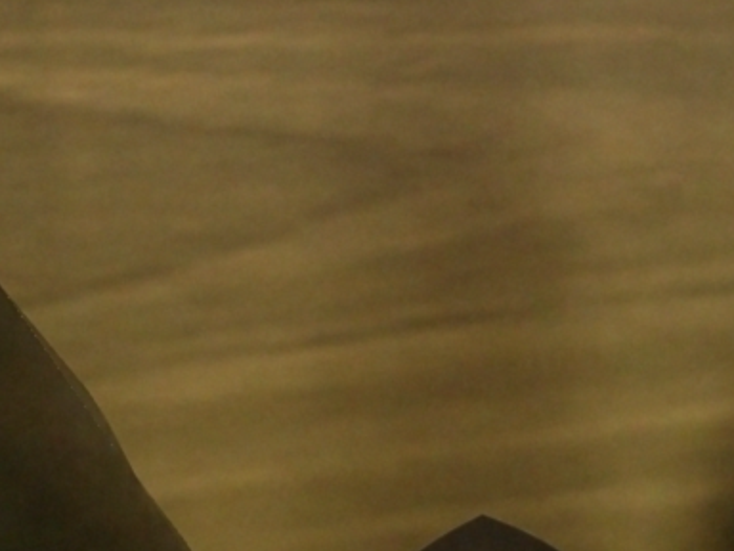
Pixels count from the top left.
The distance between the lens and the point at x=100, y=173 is 18.7 cm.
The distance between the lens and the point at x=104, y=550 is 5.8 cm.
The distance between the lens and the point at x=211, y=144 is 18.7 cm.
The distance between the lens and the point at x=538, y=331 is 17.7 cm.
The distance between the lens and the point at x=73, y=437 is 5.4 cm.
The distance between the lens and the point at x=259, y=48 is 19.1 cm.
